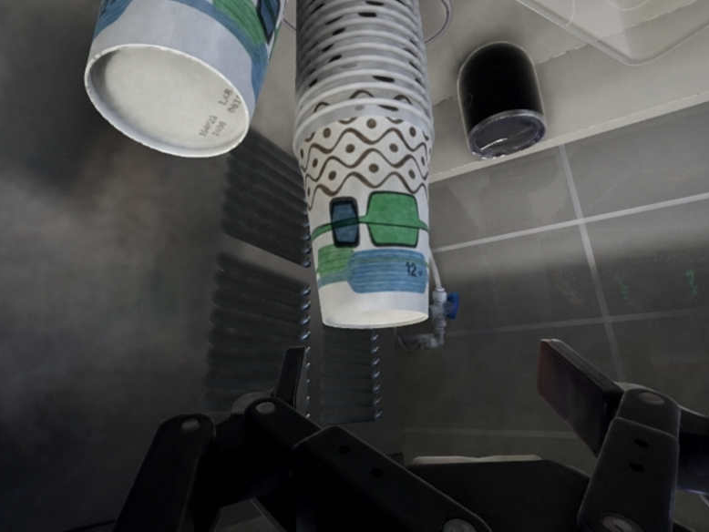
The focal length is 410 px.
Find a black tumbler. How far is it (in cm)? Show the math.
Location: (510, 73)
Opposite edges: (488, 43), (511, 153)
Apparent span = sqrt((511 - 488)**2 + (153 - 43)**2) = 112 px
Actual span ~ 12.6 cm
Distance = focal length * actual span / apparent span = 410 * 12.6 / 112 = 46.1 cm
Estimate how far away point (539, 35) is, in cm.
46.3
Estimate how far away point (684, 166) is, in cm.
40.0
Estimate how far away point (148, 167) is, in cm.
22.0
